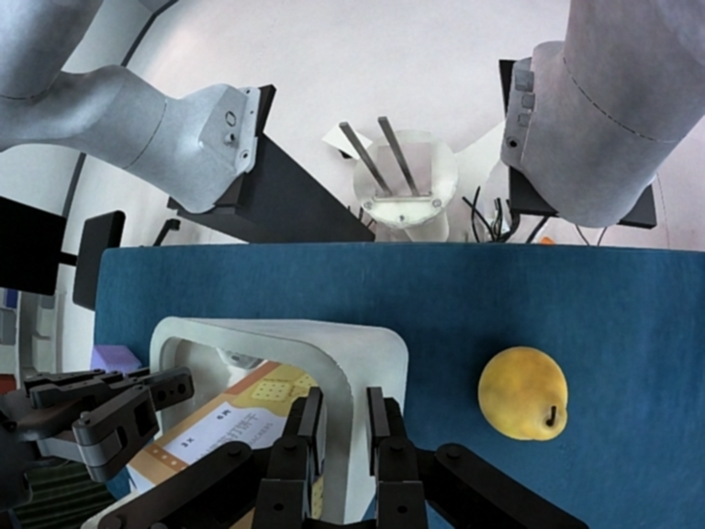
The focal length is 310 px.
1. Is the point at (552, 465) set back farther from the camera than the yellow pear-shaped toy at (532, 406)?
Yep
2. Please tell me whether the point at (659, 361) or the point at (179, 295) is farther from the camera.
point at (179, 295)
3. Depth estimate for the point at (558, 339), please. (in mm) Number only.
243
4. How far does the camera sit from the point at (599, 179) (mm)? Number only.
182
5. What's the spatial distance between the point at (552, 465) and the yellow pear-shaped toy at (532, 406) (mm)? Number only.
143
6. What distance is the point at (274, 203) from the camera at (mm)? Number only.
492
